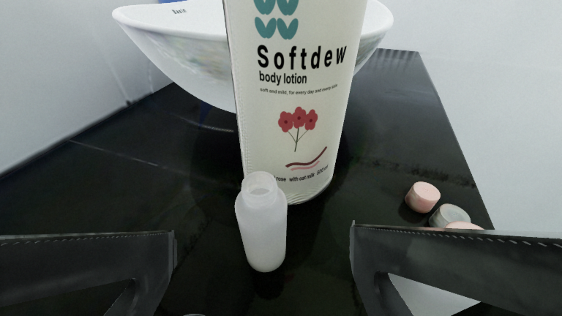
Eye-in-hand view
(1) Taking the travel bottle @ 265,227 as the reference, how far behind it is the pink cap @ 426,194 in depth? (in centimetres) Roughly is fine. Say it as you would aloud.
Solution: Eight centimetres
(2) How much deeper does the surface at 267,139 sit in the image than the surface at 239,13? (in centimetres) Roughly is fine. Say it as you would aloud.
Solution: Four centimetres
(3) From the camera's point of view, is the surface at 90,213 or the surface at 189,315 farther away?
Solution: The surface at 90,213
(4) How do the surface at 248,273 and the surface at 448,302 compare, which is closer to the camera?
Solution: The surface at 448,302
(5) How long would a straight line from the travel bottle @ 265,227 to the pink cap @ 426,194 be? (in centimetres) Roughly is fine. Say it as you would aloud.
Solution: Sixteen centimetres
(6) How far is the surface at 334,126 from where the picture was taken? (in centimetres) Roughly is fine. Say it as you would aloud.
Solution: Sixteen centimetres
(7) How far is the surface at 248,273 from the surface at 448,302? (in centimetres) Roughly is fine. Say it as you would aloud.
Solution: Thirteen centimetres
